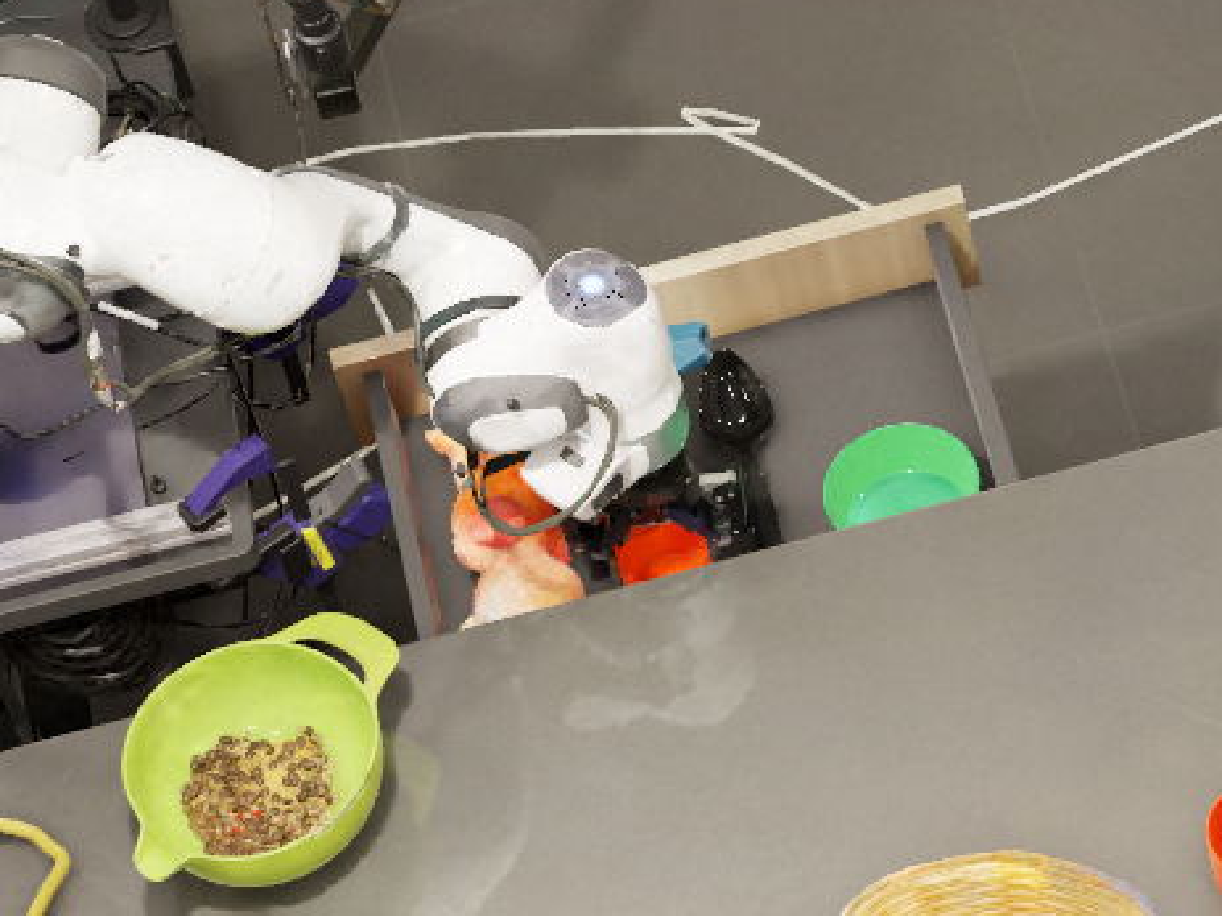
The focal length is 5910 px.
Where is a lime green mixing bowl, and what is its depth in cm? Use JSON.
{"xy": [172, 724], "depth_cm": 429.1}
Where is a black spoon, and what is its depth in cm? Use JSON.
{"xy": [729, 421], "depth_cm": 460.2}
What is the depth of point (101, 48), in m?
4.874
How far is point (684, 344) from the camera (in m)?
4.385
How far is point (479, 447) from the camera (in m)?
4.253
